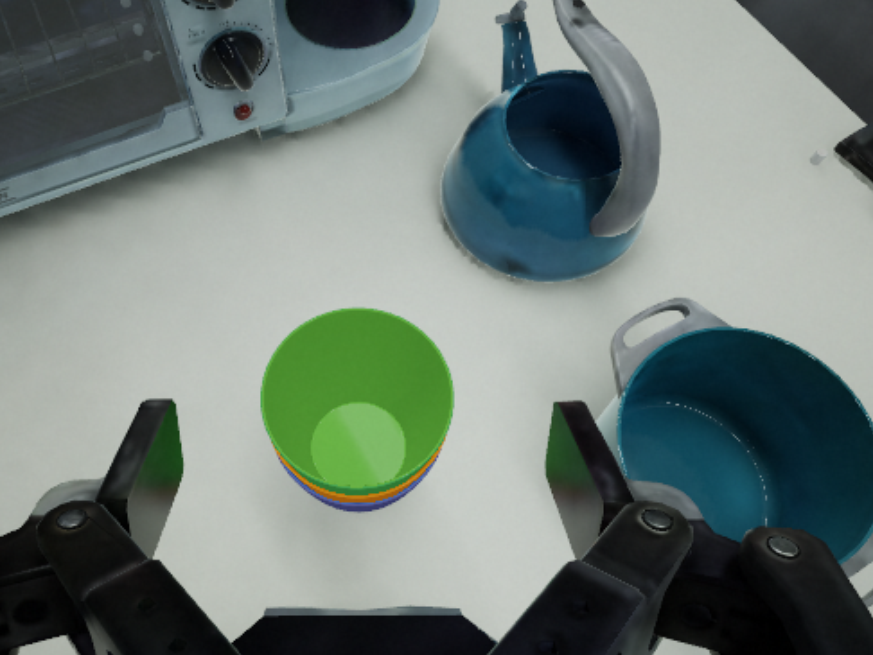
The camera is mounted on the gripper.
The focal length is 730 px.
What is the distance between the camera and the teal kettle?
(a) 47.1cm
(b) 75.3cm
(a)
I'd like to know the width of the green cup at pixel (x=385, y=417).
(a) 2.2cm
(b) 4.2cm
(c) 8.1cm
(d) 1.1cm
(c)
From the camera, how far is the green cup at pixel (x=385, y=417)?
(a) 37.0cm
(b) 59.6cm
(a)
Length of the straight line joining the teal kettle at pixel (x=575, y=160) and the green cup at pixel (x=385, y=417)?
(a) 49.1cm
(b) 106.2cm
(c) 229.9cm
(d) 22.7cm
(d)
